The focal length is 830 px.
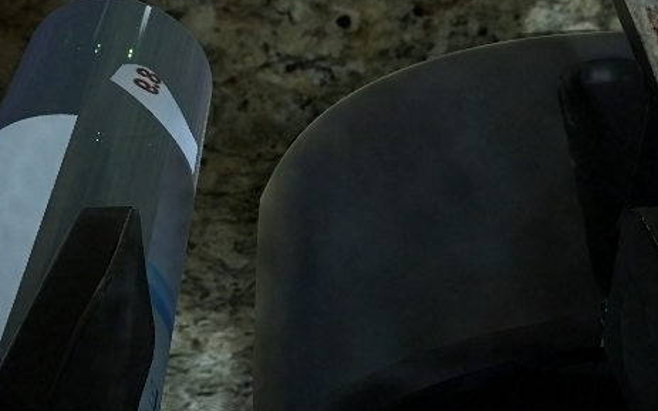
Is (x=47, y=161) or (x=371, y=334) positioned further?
(x=47, y=161)

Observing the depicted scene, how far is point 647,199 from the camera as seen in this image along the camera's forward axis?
20.4cm

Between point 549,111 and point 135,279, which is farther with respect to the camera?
point 549,111

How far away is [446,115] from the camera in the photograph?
0.908 ft

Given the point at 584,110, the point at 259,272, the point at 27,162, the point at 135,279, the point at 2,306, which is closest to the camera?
the point at 135,279

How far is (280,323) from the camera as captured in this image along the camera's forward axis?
0.882 ft

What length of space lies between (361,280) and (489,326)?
4.6cm

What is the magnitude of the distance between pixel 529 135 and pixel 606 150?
27mm

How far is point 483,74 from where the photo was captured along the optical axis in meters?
0.287

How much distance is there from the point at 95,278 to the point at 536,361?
6.20 inches

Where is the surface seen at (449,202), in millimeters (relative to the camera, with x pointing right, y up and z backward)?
(36, 1, -246)

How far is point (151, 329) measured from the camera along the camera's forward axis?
0.108m

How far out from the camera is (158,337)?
0.240m

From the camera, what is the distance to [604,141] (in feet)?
0.880

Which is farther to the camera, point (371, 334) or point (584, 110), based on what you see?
point (584, 110)

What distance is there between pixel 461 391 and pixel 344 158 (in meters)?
0.097

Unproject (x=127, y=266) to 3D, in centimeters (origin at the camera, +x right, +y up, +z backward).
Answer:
(-2.2, -0.7, -9.1)

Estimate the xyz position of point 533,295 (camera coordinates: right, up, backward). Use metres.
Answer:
(0.052, -0.023, -0.213)

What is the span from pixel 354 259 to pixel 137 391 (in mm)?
155

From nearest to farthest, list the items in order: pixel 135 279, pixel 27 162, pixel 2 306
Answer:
pixel 135 279
pixel 2 306
pixel 27 162

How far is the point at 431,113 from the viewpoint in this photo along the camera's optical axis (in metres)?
0.281

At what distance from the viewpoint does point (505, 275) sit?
22.0 cm

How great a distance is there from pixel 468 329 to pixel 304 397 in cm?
5.3
